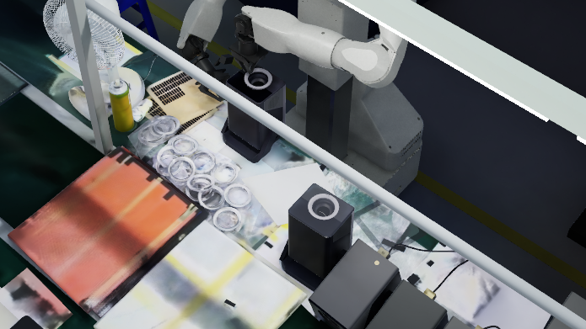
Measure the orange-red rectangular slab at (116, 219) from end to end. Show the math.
True size ≈ 45.6 cm
Edge pixels: (51, 279), (164, 176)
Apparent size = √((164 − 51)² + (279 − 176)²) = 153 px
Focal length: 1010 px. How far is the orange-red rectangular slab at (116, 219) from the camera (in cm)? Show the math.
Depth = focal length × true size / apparent size = 1010 × 45.6 / 153 = 301.0 cm
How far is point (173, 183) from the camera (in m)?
3.138
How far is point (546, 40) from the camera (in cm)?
461.4
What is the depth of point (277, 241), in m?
3.000
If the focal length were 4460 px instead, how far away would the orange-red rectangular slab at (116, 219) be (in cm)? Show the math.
Depth = focal length × true size / apparent size = 4460 × 45.6 / 153 = 1329.3 cm
